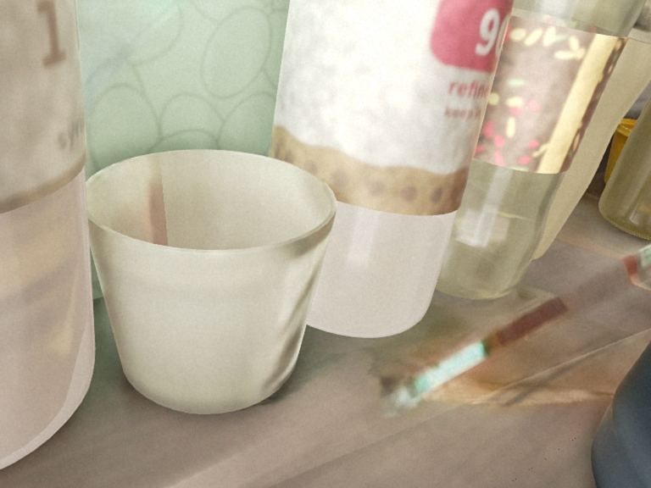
1. Do you know how wide the small off-white cup at column 164, row 237 is, in millimeters?
64
2. Measure longest side of the small off-white cup at column 164, row 237. In millimeters, please.
94
3. the depth at the small off-white cup at column 164, row 237, in millimeters?
213
